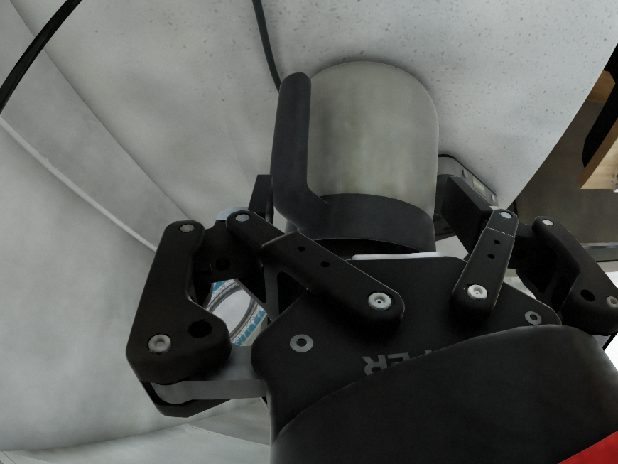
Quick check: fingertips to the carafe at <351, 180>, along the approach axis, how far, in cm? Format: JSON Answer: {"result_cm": 6.7}
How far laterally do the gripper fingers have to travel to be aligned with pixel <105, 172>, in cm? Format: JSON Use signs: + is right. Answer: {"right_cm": -32.5}
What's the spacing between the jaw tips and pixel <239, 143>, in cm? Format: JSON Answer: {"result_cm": 30.3}
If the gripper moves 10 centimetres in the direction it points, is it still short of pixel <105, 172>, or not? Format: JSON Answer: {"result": true}
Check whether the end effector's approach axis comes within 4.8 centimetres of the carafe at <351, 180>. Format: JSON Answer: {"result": true}
